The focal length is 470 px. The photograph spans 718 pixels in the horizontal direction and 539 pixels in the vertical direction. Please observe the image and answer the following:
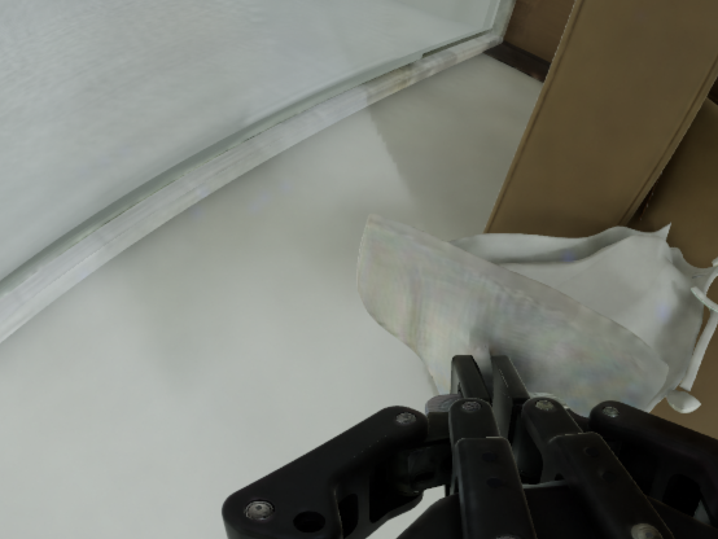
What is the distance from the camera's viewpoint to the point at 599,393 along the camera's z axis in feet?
0.478

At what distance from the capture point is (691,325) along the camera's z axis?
19.6cm

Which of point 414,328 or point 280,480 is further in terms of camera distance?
point 414,328

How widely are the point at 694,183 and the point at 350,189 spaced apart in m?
0.377

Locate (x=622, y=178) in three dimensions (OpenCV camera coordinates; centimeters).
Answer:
(18.3, -6.5, 28.4)

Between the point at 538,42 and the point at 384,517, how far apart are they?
1.049 m

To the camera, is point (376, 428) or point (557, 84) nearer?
point (376, 428)

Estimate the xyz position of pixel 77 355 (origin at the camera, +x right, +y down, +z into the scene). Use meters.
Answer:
(-0.262, 0.078, 0.373)

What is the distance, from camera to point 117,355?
381 mm

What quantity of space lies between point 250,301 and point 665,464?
39.0cm

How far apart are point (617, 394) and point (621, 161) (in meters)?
0.202

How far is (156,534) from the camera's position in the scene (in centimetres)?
29.0

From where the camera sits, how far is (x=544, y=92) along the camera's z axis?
0.290 metres

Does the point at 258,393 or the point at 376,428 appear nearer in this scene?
the point at 376,428

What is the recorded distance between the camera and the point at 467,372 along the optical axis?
14.5cm

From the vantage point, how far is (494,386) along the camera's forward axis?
15.1 centimetres

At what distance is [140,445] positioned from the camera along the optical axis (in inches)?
13.14

